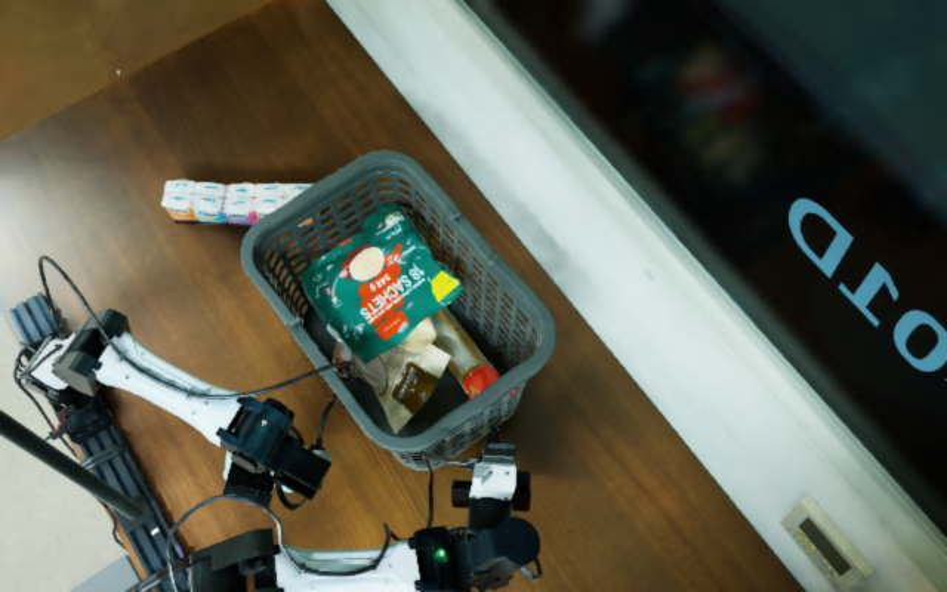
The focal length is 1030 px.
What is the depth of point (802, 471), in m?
1.311
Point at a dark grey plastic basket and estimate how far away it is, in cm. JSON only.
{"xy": [441, 426], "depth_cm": 136.3}
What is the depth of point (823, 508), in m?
1.317
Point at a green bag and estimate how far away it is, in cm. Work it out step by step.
Pixel: (400, 293)
Edge pixels: (325, 326), (427, 245)
Span in the image = sqrt((427 - 325)^2 + (326 - 245)^2) = 130 px
Real span ≈ 19.6 cm
Distance from the camera = focal length * real span / span in the image = 1030 * 19.6 / 130 = 155.3 cm
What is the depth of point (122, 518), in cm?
158.1
